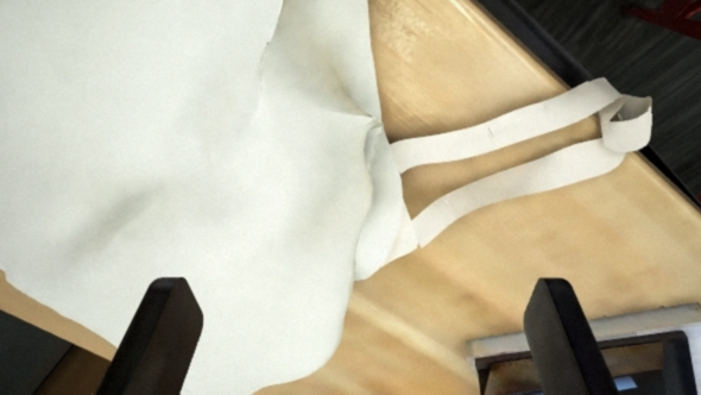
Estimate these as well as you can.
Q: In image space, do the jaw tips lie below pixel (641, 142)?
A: Yes.
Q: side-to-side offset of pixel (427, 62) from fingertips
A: I'd say 0.036 m to the right.
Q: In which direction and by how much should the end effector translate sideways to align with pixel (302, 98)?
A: Roughly 0.036 m to the left.
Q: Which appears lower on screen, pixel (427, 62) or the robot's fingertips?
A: In the frame, the robot's fingertips appear lower than pixel (427, 62).
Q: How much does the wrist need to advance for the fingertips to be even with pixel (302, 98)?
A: Approx. 0.114 m.
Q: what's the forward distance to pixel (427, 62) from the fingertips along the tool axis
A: Something like 0.182 m.
